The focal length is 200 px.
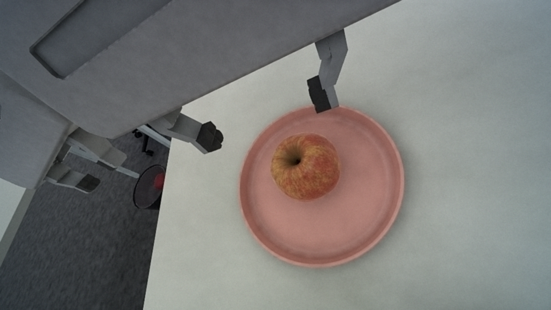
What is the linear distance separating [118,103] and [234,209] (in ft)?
0.700

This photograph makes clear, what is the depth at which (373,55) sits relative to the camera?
29.5 cm

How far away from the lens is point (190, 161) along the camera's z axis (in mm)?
377

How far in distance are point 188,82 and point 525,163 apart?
28.3cm

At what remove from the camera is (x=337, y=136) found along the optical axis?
26.5 cm

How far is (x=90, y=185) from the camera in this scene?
0.258 meters

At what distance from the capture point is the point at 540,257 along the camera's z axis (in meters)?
0.158

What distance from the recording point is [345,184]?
23.7 centimetres

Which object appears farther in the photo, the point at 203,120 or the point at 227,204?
the point at 203,120

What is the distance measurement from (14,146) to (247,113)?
267mm

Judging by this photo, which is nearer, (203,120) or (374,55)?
(374,55)

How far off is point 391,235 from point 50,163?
356 millimetres

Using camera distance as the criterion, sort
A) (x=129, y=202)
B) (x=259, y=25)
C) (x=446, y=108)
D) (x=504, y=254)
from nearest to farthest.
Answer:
(x=259, y=25), (x=504, y=254), (x=446, y=108), (x=129, y=202)

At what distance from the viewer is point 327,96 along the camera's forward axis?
0.120 metres

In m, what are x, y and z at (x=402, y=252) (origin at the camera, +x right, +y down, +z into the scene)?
(0.122, 0.093, 0.195)

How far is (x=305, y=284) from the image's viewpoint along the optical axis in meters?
0.219

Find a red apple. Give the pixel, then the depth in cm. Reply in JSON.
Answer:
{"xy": [302, 157], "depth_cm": 19.9}

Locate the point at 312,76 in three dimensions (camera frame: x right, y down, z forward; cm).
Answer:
(6.0, -12.8, 33.0)
